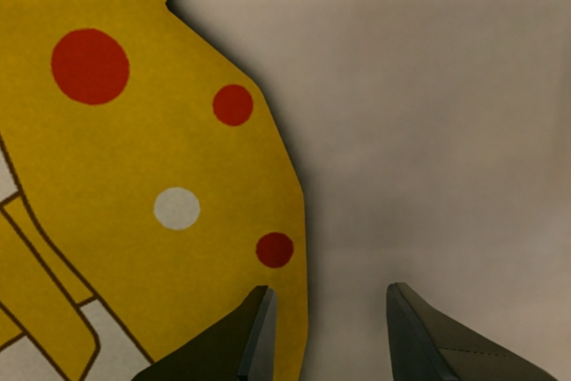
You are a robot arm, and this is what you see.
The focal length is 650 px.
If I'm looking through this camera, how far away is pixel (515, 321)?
About 24.1 cm.
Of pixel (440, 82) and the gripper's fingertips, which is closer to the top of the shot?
Pixel (440, 82) is closer to the top edge than the gripper's fingertips.
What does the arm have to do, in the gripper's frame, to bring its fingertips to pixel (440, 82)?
Move the gripper 3.6 cm to the right, 7.6 cm up and 2.1 cm forward.
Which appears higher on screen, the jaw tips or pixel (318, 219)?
Pixel (318, 219) is higher in the image.
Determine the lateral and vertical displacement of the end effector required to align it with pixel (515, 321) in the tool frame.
In gripper coordinates, pointing the fingers straight at pixel (515, 321) calls for a shift of 7.0 cm to the right and 1.0 cm down.
